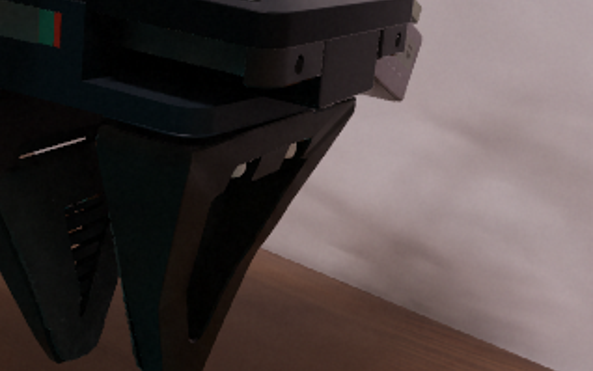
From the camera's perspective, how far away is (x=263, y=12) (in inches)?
5.56

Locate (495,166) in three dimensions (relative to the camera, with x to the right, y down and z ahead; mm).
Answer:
(102, -9, 421)

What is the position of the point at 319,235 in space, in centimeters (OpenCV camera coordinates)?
(1.5, 2.9, 50.2)

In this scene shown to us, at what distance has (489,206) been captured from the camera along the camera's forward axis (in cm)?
42.3

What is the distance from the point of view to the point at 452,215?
0.439 metres

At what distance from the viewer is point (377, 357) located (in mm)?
375

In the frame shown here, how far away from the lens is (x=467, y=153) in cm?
43.2

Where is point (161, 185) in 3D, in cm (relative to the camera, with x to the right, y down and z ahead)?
(-2.4, 0.0, 16.0)

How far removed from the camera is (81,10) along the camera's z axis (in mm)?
159

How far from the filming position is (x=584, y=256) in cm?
38.7

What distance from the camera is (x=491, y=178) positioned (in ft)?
1.385

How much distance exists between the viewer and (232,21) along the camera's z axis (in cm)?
14.4
